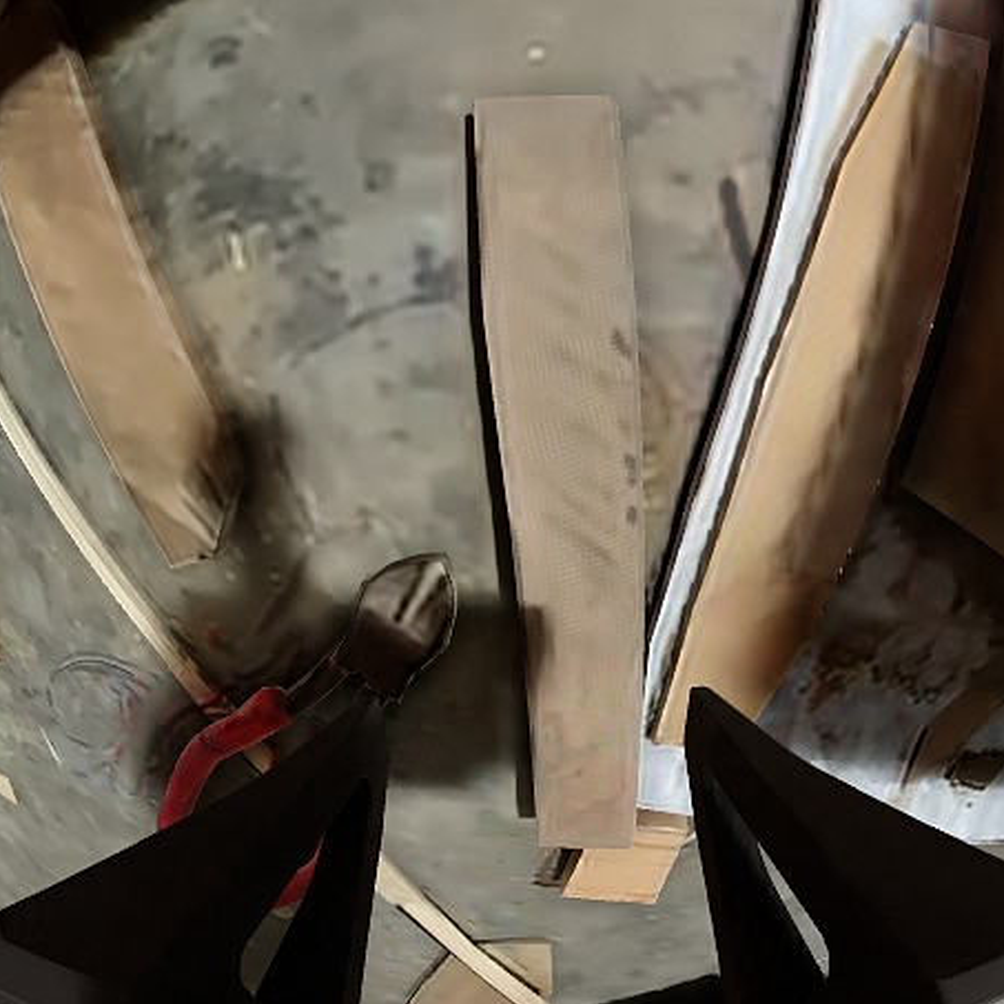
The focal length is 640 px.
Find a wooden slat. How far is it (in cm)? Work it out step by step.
Pixel: (537, 247)
Endpoints: (503, 476), (642, 467)
Span in the image = sqrt((642 - 503)^2 + (476 - 467)^2) = 139 px
True span ≈ 3.6 cm
Depth = focal length * true span / span in the image = 640 * 3.6 / 139 = 16.6 cm
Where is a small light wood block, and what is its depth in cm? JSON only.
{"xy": [590, 880], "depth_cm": 21.1}
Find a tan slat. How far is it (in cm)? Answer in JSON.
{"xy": [874, 340], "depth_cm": 15.0}
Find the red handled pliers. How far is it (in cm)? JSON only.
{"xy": [404, 608], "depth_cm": 18.5}
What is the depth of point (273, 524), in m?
0.19
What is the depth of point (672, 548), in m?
0.18
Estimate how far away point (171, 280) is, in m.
0.17
